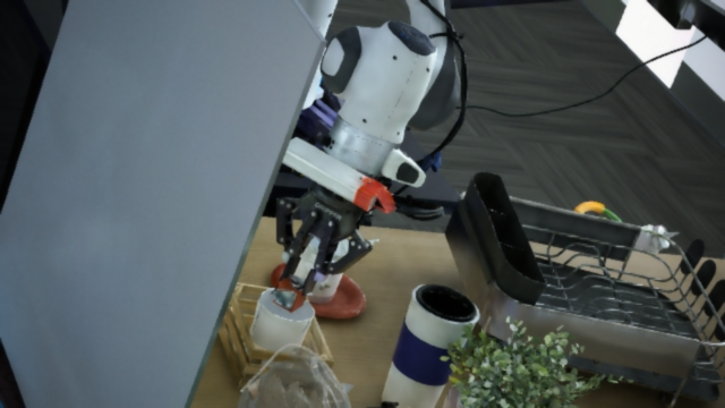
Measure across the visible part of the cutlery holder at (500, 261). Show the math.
True span ~ 7.6 cm
Opposite edges: (474, 252), (524, 230)
Apparent span = sqrt((524 - 474)**2 + (252 - 230)**2) = 55 px
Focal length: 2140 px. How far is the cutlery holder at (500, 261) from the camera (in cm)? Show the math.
Distance = focal length * true span / apparent span = 2140 * 7.6 / 55 = 295.7 cm
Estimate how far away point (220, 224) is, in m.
2.29
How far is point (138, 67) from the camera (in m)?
2.56
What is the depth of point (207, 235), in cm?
231.1
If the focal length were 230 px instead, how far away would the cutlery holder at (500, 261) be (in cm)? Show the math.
Distance = focal length * true span / apparent span = 230 * 7.6 / 55 = 31.8 cm
